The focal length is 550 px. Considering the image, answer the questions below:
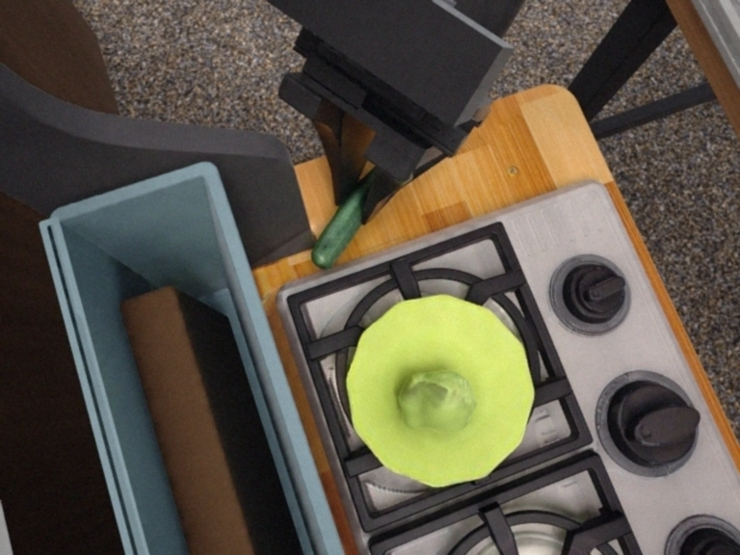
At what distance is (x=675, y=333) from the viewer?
0.337 m

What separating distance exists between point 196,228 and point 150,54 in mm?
879

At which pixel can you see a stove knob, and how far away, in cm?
(601,299), 31.2 cm

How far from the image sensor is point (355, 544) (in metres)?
0.307

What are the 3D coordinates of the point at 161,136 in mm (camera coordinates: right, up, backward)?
(-64, 44, -169)

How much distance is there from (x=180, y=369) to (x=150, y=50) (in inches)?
36.27

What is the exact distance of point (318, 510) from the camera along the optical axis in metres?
0.154

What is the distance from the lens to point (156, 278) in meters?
0.238

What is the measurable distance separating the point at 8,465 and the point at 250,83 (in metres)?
0.751

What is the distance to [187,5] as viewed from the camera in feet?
3.156

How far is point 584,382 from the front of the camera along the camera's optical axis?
317mm

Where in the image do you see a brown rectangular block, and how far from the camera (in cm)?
(208,443), 18.2 cm

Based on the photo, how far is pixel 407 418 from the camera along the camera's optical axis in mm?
272

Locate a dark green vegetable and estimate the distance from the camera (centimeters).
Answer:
(334, 231), 32.5 centimeters

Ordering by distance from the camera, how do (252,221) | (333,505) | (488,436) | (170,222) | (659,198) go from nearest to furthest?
(170,222) → (252,221) → (488,436) → (333,505) → (659,198)

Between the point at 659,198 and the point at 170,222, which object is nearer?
the point at 170,222

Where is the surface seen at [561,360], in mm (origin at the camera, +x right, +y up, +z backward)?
(112, -49, -319)

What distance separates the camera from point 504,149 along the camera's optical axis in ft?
1.171

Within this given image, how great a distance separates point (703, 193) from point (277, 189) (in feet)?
3.045

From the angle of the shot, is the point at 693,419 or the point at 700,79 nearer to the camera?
the point at 693,419
